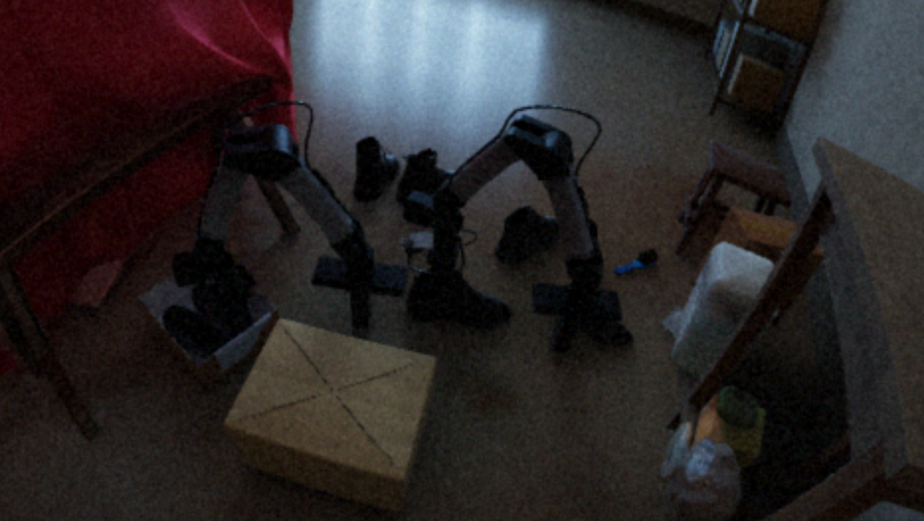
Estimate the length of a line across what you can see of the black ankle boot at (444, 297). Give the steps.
Physical size: about 25.8 cm
Opposite edges: (408, 293), (506, 304)
Apparent size = sqrt((506 - 408)^2 + (304 - 293)^2) = 99 px
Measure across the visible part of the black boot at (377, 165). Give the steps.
Physical size: about 18.1 cm
Opposite edges: (375, 199), (379, 143)
Apparent size = sqrt((379 - 375)^2 + (199 - 143)^2) = 56 px
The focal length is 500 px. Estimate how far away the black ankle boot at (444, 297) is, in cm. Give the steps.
Depth = focal length * physical size / apparent size = 500 * 25.8 / 99 = 130.3 cm
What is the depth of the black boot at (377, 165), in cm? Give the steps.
Depth = focal length * physical size / apparent size = 500 * 18.1 / 56 = 161.6 cm
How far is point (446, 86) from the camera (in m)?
2.302
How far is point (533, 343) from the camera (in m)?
1.202
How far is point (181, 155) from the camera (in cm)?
124.1
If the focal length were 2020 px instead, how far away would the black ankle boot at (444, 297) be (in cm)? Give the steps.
Depth = focal length * physical size / apparent size = 2020 * 25.8 / 99 = 526.4 cm
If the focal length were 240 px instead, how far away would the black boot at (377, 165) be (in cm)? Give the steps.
Depth = focal length * physical size / apparent size = 240 * 18.1 / 56 = 77.6 cm
